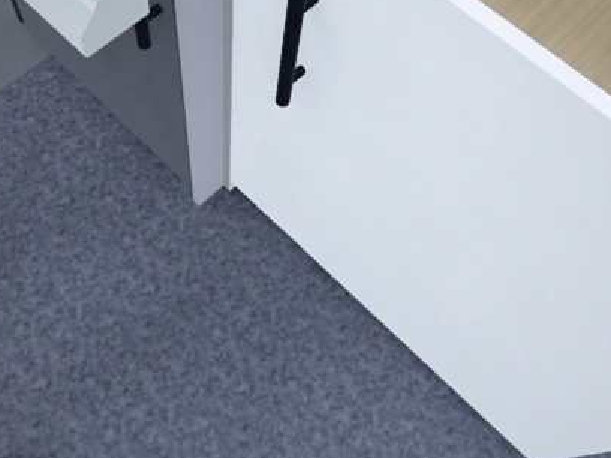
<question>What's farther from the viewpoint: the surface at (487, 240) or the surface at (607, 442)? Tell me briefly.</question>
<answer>That's the surface at (607, 442).</answer>
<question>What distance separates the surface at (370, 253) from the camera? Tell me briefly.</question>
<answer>I'd estimate 669 mm.</answer>
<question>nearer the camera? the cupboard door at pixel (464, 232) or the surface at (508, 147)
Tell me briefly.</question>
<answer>The surface at (508, 147) is closer.</answer>
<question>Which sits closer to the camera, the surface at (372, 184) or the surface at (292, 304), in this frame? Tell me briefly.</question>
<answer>The surface at (372, 184) is nearer.</answer>
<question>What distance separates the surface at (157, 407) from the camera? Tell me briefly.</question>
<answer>Around 737 mm.</answer>
